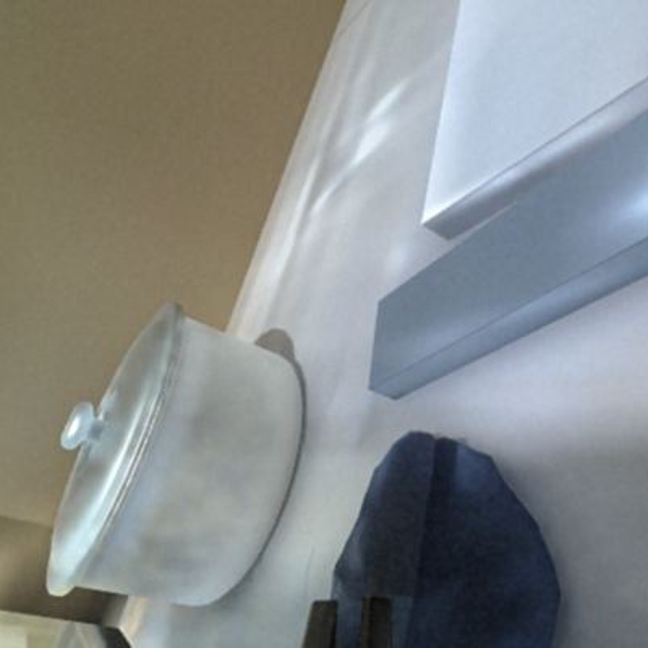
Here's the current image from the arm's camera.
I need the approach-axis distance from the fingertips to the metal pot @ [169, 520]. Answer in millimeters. 146
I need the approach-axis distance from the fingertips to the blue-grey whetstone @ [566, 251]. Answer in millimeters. 47
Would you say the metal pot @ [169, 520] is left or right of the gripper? left
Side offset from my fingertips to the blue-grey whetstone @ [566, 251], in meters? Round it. 0.07 right
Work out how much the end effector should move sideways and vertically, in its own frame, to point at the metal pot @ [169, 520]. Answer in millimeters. 102 left, 19 down
